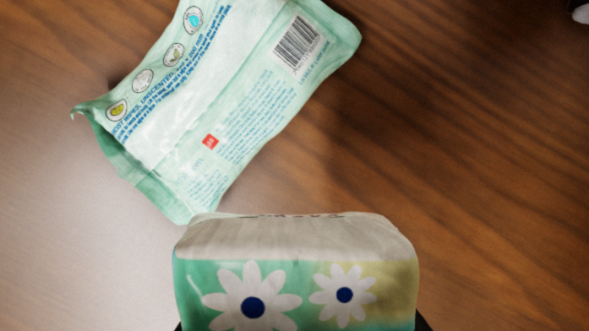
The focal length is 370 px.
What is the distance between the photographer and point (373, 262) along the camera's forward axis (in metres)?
0.07

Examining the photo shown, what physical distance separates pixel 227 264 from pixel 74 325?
0.19 metres

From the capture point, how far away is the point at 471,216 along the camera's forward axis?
8.02 inches

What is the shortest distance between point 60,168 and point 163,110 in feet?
0.27

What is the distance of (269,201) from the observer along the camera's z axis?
201 mm

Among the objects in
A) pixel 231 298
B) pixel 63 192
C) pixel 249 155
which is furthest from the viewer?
pixel 63 192

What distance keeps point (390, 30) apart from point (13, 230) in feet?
0.74

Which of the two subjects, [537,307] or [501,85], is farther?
[537,307]

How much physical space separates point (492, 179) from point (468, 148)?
0.072ft

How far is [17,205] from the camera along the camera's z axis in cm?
20.1

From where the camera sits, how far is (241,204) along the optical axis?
0.661 feet

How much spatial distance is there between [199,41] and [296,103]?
0.158 ft

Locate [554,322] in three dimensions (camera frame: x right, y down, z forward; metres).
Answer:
(0.150, 0.091, 0.216)

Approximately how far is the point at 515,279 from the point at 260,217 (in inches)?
7.51

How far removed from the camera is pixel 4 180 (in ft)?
0.65

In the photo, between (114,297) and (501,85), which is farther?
(114,297)

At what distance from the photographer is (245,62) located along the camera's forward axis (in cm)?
15.7

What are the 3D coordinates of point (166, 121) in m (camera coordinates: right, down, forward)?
(-0.054, -0.019, 0.160)

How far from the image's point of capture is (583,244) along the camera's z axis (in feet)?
0.68

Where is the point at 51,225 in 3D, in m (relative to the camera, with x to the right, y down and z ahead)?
(-0.132, 0.033, 0.203)

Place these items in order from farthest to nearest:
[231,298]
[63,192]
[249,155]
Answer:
1. [63,192]
2. [249,155]
3. [231,298]

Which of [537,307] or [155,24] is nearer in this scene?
[155,24]

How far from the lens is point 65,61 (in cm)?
18.7
